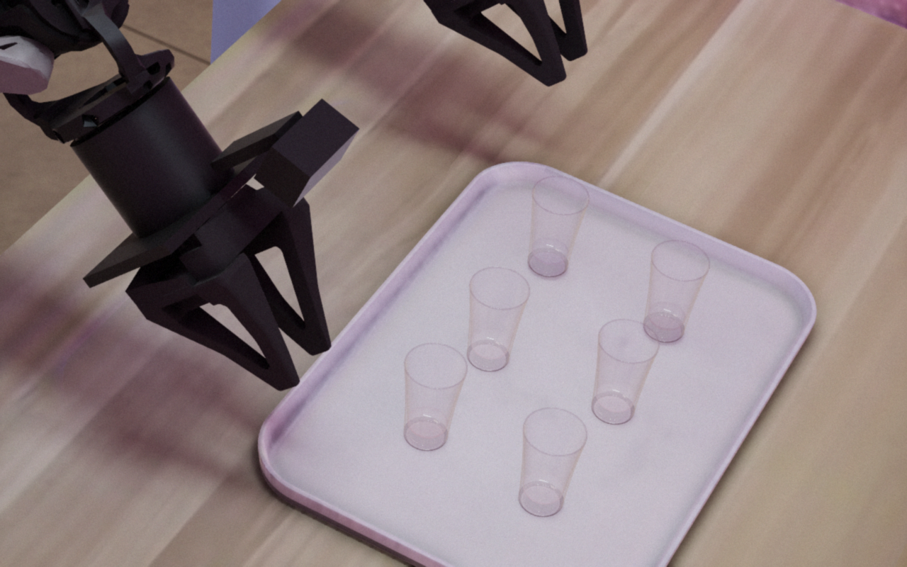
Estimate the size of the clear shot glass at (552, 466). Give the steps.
True size ≈ 5.9 cm
Endpoints: (549, 515), (556, 407)
Apparent size = √((556 − 549)² + (515 − 407)²) = 108 px
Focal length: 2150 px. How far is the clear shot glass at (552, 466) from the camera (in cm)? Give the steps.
Distance from the camera = focal length × true size ÷ apparent size = 2150 × 5.9 ÷ 108 = 117.5 cm
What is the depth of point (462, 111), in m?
1.361
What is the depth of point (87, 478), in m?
1.110
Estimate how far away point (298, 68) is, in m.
1.374
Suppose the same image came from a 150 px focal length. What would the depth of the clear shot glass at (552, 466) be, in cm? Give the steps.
Distance from the camera = focal length × true size ÷ apparent size = 150 × 5.9 ÷ 108 = 8.2 cm
